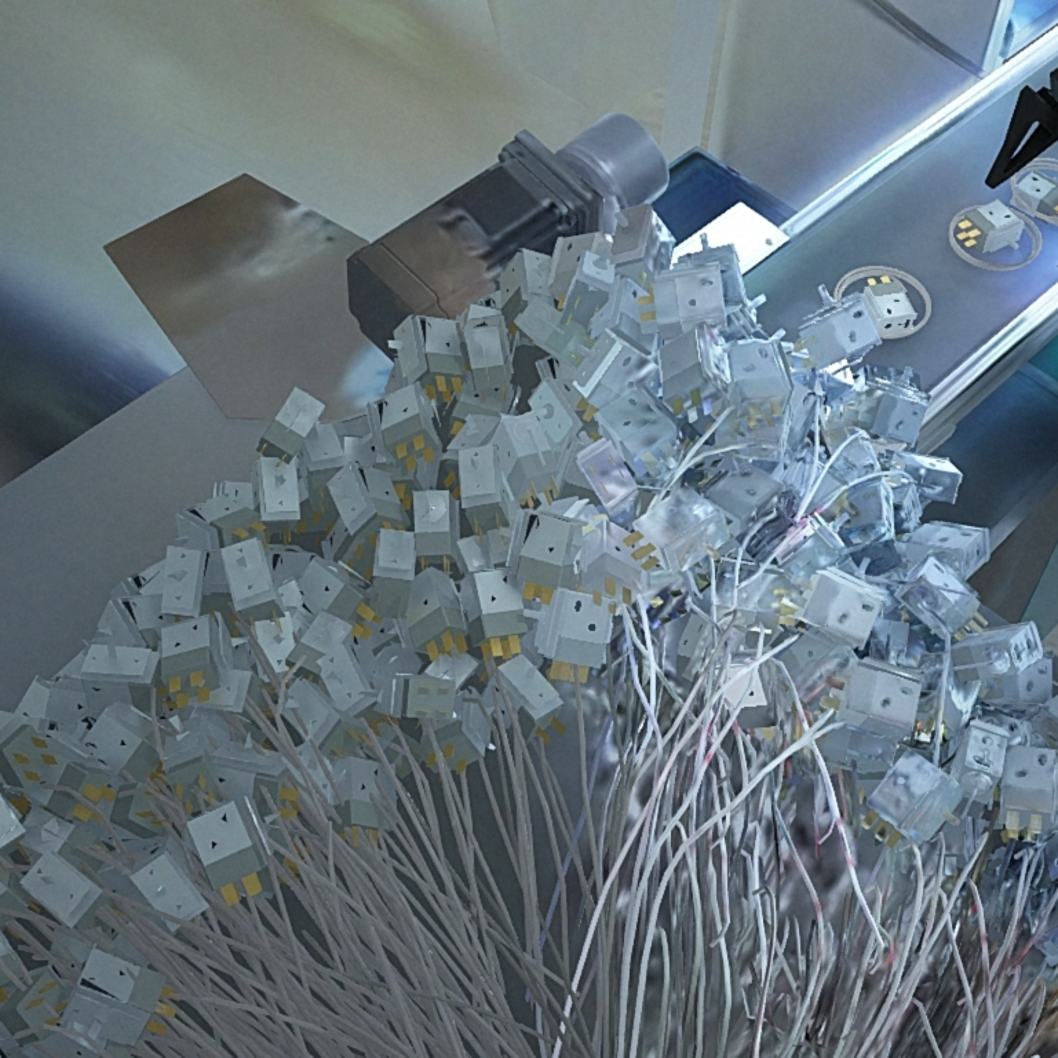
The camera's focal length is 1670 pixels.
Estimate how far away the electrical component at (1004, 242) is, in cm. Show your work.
Actual size: about 8.2 cm
Edge pixels: (956, 216), (1032, 258)
Size in the image = sqrt((1032 - 956)^2 + (258 - 216)^2) = 87 px
Distance from the camera = focal length * actual size / size in the image = 1670 * 8.2 / 87 = 157.4 cm
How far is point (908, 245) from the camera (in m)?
1.523
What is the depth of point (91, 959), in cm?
84.3
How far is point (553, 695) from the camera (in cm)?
96.4
